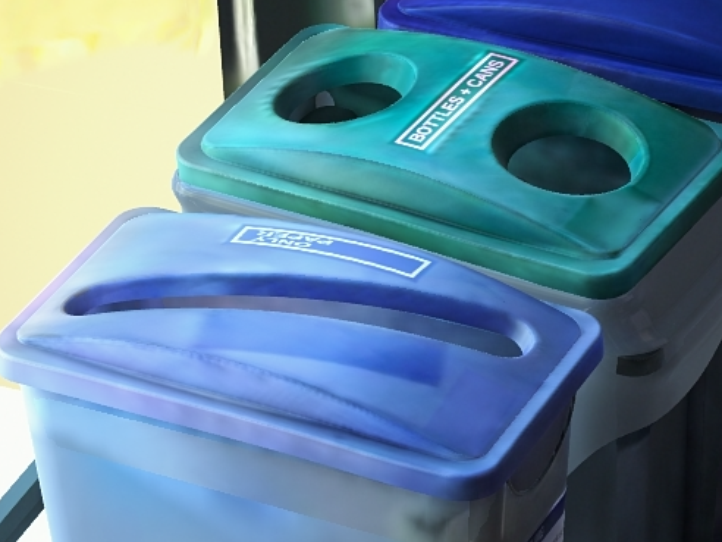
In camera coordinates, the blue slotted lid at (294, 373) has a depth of 3.72m.
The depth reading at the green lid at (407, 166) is 3.97m.
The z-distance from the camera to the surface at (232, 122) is 4.12m.
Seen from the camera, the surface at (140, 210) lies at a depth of 4.03m.
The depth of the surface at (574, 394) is 3.80m.
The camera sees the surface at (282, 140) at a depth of 4.05m.
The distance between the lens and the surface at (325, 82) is 4.19m.
